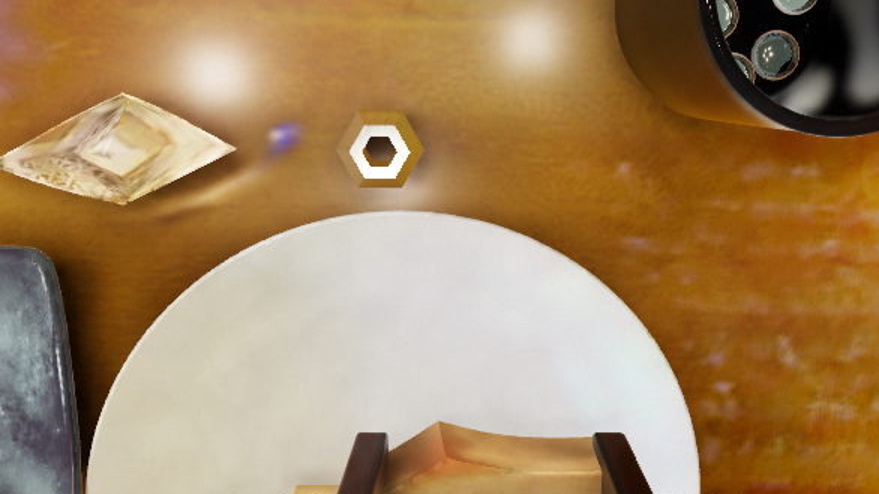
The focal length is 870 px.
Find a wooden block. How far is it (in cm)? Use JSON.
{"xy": [497, 482], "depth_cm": 18.4}
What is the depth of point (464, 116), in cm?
31.4
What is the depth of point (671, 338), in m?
0.34
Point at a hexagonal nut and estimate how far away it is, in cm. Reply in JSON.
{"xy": [357, 155], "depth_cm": 28.8}
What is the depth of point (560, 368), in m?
0.33
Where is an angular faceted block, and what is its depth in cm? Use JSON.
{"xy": [153, 153], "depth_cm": 29.8}
